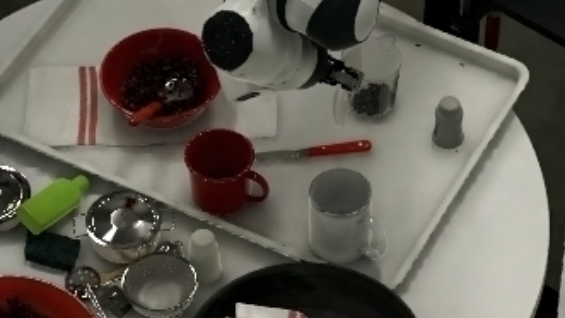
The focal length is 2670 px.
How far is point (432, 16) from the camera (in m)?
3.95
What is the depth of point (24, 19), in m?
3.71
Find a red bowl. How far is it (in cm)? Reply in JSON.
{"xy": [137, 50], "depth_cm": 363.4}
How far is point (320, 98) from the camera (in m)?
3.66
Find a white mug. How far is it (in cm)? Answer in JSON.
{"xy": [340, 224], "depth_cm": 342.7}
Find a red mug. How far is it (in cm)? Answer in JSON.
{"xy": [221, 161], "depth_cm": 355.4}
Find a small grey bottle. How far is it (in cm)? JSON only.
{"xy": [449, 125], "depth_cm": 358.5}
